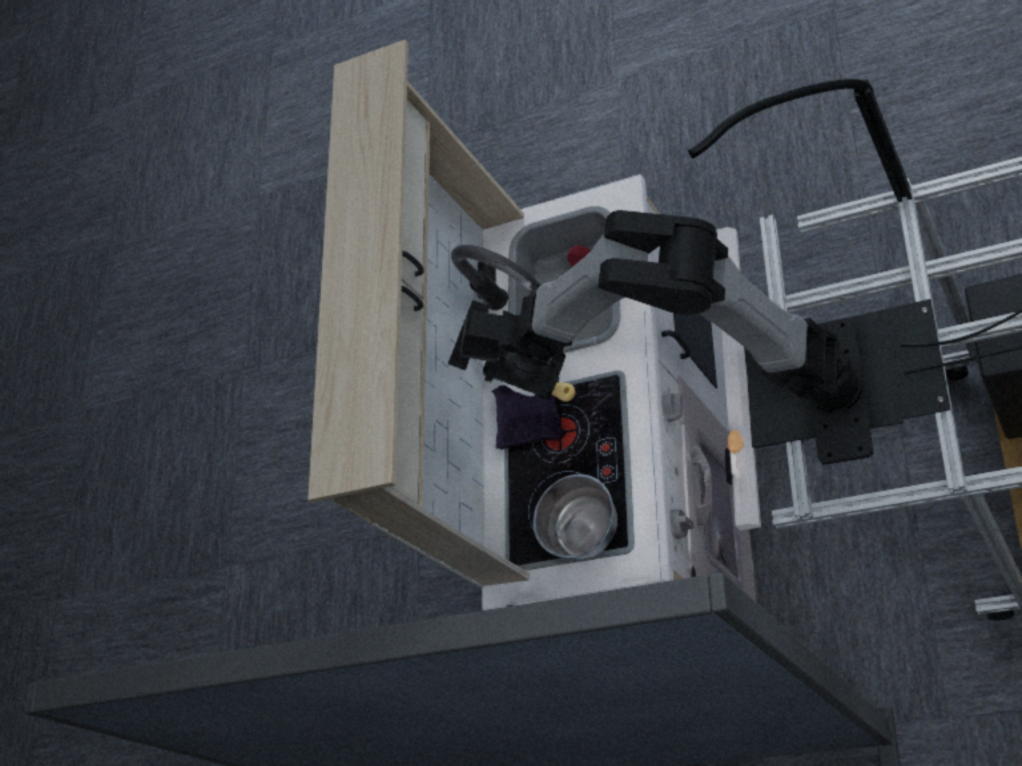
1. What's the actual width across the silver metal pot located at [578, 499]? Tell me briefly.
About 0.12 m across.
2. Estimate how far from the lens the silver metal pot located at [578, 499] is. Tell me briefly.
Roughly 1.84 m.
